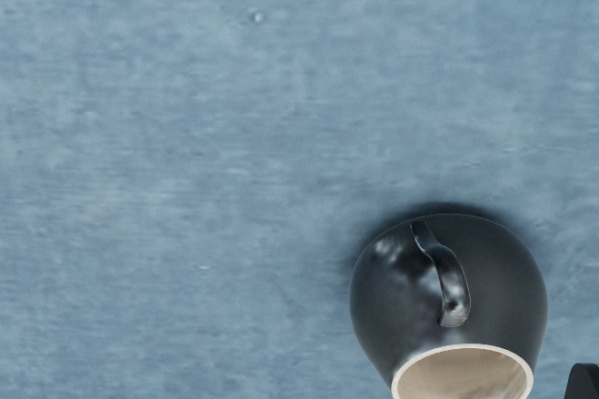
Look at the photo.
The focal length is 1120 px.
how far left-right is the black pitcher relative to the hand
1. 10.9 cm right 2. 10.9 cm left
1
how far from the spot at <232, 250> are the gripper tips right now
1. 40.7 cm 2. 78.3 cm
1
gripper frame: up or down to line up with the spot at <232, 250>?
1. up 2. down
2
